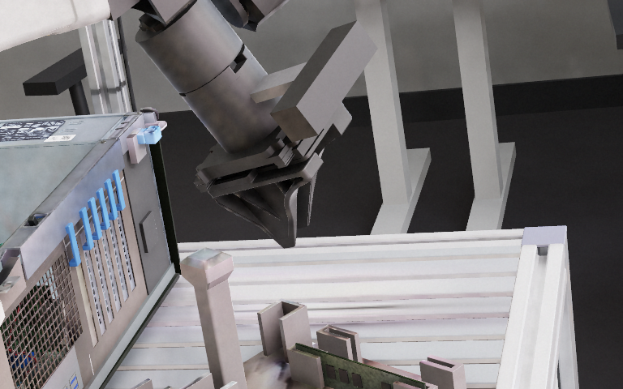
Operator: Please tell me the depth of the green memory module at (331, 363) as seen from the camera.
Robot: 4 feet
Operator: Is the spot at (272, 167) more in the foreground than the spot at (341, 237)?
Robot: yes
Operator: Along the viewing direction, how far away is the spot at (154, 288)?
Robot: 4 feet
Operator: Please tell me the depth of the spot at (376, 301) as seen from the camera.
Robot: 4 feet
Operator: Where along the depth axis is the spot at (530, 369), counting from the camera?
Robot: 4 feet
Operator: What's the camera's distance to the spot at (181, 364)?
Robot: 4 feet
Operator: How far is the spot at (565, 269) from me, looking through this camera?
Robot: 4 feet
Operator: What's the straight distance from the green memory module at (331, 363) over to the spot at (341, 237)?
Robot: 1 foot
